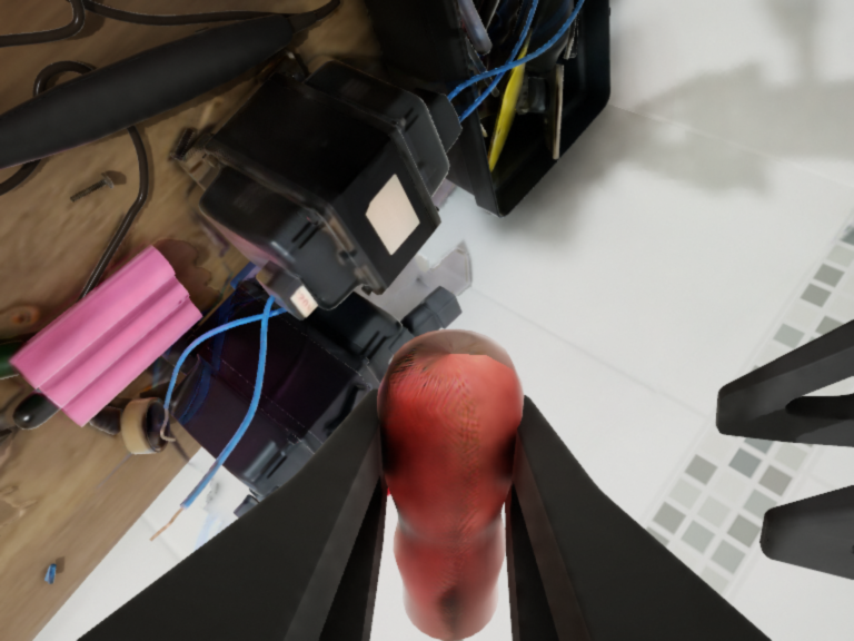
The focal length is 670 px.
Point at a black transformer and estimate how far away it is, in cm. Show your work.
Position in the image: (319, 165)
Edge pixels: (250, 260), (406, 91)
Size in pixels = √((406 − 250)² + (260 − 91)²) = 230 px
True size ≈ 14.3 cm
Depth = focal length × true size ÷ size in pixels = 670 × 14.3 ÷ 230 = 41.7 cm
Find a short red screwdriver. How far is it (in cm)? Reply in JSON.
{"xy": [474, 382], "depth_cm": 9.2}
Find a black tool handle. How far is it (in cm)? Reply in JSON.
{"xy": [72, 115], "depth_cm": 32.3}
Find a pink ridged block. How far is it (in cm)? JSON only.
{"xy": [57, 366], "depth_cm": 39.5}
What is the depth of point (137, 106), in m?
0.346
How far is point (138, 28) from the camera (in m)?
0.367
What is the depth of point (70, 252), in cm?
39.7
